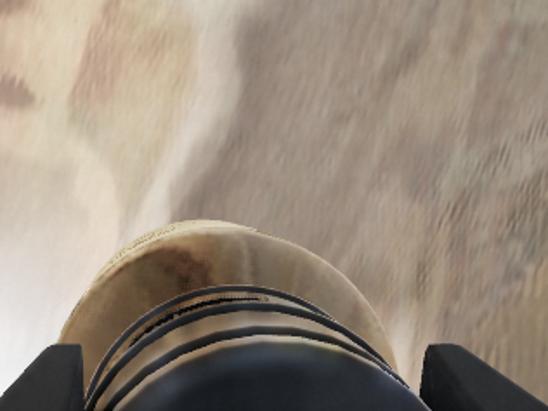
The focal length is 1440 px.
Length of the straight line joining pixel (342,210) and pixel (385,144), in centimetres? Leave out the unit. 1.9
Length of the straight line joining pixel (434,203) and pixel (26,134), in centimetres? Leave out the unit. 10.2
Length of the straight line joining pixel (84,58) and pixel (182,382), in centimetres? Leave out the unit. 25.8
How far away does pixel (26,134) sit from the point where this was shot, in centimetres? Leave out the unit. 35.2
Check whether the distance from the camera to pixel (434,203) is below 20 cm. No
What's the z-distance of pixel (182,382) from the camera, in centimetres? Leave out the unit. 10.3
